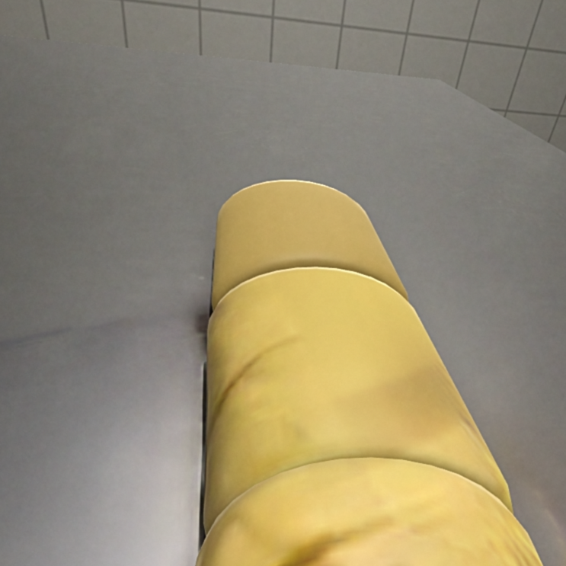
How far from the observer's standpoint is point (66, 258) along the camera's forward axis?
235 millimetres

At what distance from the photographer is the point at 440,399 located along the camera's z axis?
135 millimetres

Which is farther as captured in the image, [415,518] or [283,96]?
[283,96]

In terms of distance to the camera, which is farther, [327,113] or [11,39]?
[11,39]

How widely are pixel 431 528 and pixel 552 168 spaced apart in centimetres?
42.6

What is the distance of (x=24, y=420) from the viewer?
0.154 m

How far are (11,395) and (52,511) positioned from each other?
4.9 cm

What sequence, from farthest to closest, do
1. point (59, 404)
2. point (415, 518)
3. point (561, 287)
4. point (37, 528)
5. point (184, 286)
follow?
point (561, 287) → point (184, 286) → point (59, 404) → point (37, 528) → point (415, 518)

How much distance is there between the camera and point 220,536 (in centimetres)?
10.3

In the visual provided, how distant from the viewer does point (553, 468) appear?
5.83 inches

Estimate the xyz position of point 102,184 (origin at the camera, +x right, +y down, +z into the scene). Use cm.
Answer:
(-11.1, -6.0, 31.1)

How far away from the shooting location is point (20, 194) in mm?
289

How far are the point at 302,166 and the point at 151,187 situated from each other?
117 mm

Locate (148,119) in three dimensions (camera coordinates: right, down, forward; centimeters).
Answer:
(-11.5, -14.1, 43.6)

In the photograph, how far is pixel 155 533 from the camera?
12.5 centimetres

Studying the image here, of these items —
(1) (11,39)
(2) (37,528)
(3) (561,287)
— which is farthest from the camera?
(1) (11,39)

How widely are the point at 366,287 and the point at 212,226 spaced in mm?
124

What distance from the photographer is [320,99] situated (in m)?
0.571

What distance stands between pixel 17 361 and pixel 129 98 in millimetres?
380

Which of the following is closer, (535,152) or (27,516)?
(27,516)

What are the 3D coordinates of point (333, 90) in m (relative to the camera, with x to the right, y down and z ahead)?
(0.066, -0.245, 0.623)

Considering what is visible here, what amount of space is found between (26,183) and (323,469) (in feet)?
0.893

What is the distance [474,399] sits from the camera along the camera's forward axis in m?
0.173
